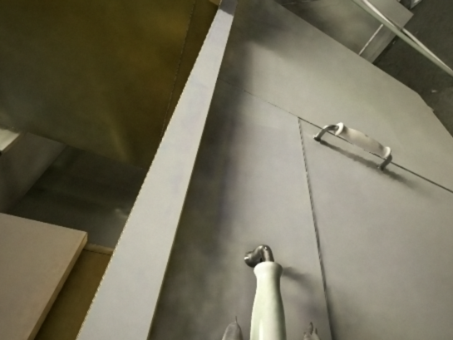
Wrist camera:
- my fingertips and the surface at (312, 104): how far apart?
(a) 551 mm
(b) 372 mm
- (b) 372 mm
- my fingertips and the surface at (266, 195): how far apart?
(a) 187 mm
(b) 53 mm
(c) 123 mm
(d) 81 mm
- (c) 123 mm
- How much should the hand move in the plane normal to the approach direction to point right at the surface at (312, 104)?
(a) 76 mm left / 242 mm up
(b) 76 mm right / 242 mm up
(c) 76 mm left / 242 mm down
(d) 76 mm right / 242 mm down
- (b) 76 mm right / 242 mm up
